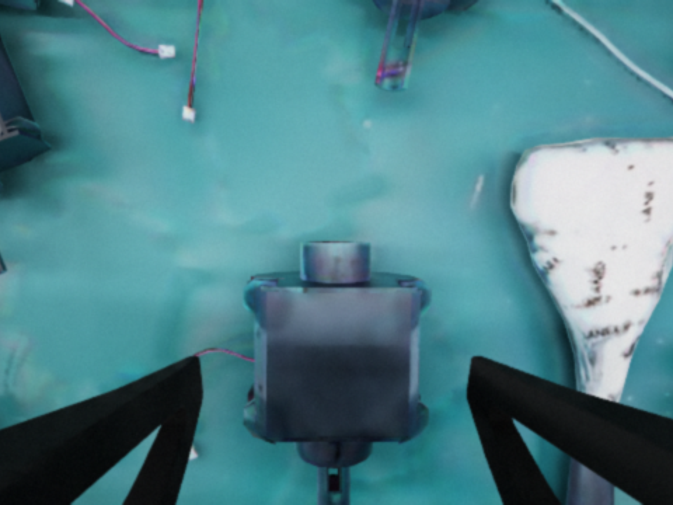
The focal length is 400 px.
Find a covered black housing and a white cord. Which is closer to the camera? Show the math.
Covered black housing: pixel (313, 397), depth ≈ 14.0 cm
White cord: pixel (613, 49), depth ≈ 18.4 cm
Depths: 14.0 < 18.4
Closer: covered black housing
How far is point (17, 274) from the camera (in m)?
0.192
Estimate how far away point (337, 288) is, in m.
0.137
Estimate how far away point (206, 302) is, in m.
0.193
